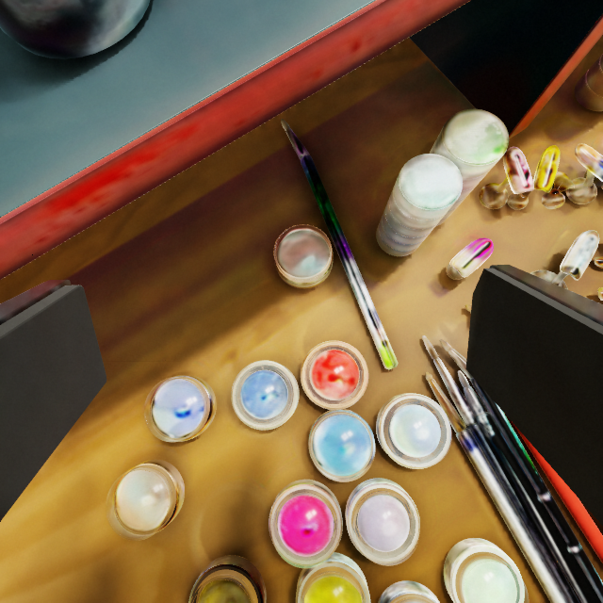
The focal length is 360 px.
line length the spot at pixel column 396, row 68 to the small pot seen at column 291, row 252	168 millimeters
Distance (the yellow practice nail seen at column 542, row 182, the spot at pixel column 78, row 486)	328 millimeters
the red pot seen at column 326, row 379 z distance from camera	201 millimeters
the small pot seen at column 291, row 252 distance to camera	219 millimeters
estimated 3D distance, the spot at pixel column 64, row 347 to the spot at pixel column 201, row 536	186 millimeters
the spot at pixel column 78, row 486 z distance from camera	212 millimeters
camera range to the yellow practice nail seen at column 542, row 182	216 millimeters
